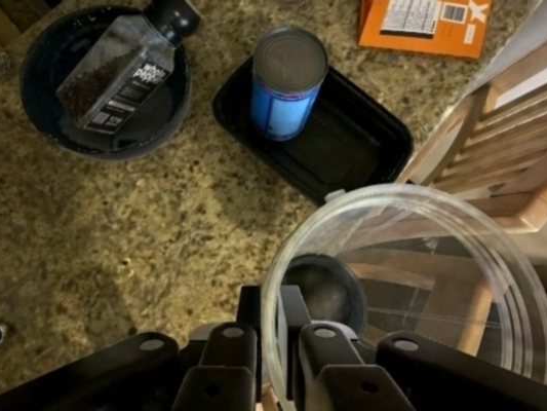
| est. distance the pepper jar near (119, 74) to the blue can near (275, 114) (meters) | 0.16 |
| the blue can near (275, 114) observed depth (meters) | 0.36 |
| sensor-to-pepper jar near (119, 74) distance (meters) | 0.33 |
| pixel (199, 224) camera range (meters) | 0.39 |
